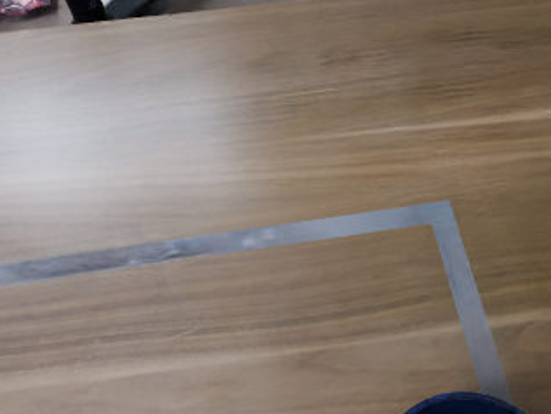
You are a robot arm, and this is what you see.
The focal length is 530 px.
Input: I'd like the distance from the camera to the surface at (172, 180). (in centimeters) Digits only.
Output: 43.1
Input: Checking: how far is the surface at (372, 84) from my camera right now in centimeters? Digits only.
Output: 46.9
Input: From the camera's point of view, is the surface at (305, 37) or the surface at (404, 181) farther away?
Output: surface at (305, 37)
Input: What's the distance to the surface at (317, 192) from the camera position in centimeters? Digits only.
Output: 41.4
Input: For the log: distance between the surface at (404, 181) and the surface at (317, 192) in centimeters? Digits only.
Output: 6.9
